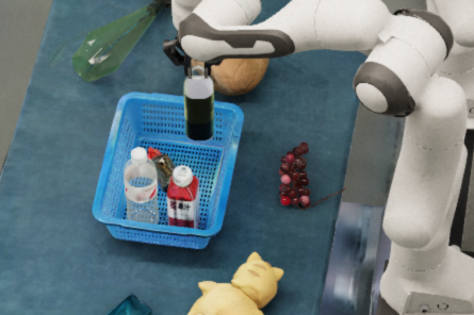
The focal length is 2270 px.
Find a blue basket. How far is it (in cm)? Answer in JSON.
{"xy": [232, 119], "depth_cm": 470.4}
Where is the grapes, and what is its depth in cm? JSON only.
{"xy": [294, 155], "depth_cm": 467.8}
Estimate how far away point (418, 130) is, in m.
4.049
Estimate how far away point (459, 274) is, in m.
4.435
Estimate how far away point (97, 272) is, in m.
4.583
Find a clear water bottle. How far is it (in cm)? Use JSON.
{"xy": [145, 194], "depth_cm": 452.8}
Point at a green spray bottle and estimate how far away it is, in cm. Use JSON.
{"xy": [117, 38], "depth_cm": 485.6}
